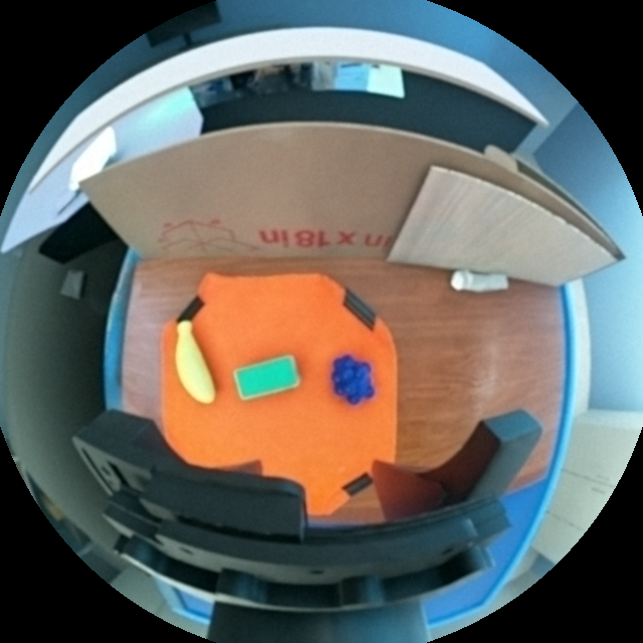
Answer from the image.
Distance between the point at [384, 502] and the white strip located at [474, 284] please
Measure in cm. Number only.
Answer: 29.4
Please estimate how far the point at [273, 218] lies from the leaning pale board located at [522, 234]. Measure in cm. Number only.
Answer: 27.7
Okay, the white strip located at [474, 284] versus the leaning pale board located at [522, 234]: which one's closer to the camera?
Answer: leaning pale board
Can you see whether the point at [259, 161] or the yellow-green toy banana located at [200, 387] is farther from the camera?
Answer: yellow-green toy banana located at [200, 387]
